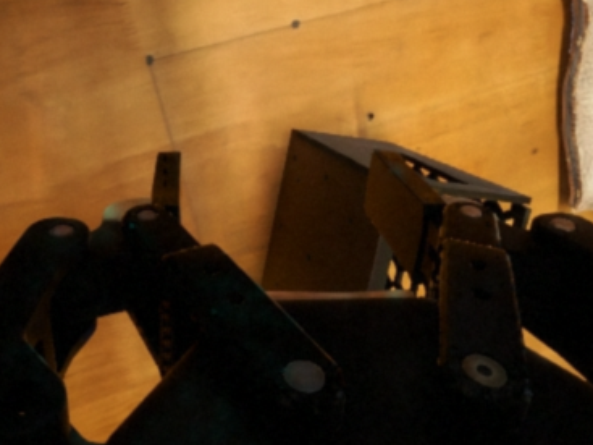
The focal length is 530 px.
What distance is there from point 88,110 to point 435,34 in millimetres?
250

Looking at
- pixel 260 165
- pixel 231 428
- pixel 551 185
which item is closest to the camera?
pixel 231 428

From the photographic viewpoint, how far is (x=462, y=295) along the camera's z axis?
9.9 centimetres

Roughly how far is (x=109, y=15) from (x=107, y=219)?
0.761 feet

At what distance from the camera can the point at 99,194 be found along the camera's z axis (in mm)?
343

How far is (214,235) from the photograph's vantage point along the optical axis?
1.253ft

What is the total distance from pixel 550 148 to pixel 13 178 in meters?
0.402

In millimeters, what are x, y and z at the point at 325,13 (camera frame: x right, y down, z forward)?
(19, -142, 354)

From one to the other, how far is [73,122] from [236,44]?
11.9cm

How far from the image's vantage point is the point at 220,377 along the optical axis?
8.5 cm

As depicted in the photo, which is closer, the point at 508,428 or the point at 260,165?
the point at 508,428

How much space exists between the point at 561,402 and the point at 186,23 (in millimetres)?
299

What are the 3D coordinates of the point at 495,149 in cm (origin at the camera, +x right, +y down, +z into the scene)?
(14.8, -5.9, 43.9)

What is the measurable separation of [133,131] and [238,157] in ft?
0.247

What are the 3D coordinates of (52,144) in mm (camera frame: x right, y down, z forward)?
(-158, -49, 320)

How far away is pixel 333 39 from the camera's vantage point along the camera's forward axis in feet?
1.189

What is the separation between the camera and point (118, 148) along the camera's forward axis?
33.6cm

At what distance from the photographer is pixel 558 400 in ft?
0.300

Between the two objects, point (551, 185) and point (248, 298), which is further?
point (551, 185)

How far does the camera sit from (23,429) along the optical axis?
70 mm

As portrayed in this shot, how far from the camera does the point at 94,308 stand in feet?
0.383

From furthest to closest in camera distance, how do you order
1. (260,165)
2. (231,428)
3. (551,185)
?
(551,185)
(260,165)
(231,428)
